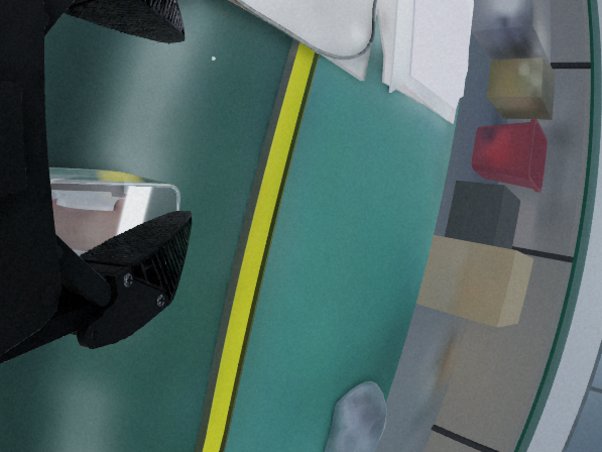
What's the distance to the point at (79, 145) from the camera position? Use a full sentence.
The point at (79, 145) appears at a camera distance of 30.1 cm.

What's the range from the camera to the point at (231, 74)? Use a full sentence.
The camera is separated from the point at (231, 74) by 39.0 cm.

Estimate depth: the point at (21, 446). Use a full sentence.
In this image, the depth of the point at (21, 446) is roughly 28.6 cm.

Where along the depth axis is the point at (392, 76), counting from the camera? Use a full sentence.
The scene depth at the point at (392, 76) is 52.9 cm.

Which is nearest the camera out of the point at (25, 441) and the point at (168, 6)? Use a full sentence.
Between the point at (25, 441) and the point at (168, 6), the one closer to the camera is the point at (168, 6).

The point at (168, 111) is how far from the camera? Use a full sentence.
The camera is separated from the point at (168, 111) by 35.3 cm.

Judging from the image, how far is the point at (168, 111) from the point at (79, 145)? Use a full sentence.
distance from the point at (168, 111) to the point at (79, 145) is roughly 9.4 cm

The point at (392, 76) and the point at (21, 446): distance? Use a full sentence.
The actual distance between the point at (392, 76) and the point at (21, 446) is close to 65.1 cm.

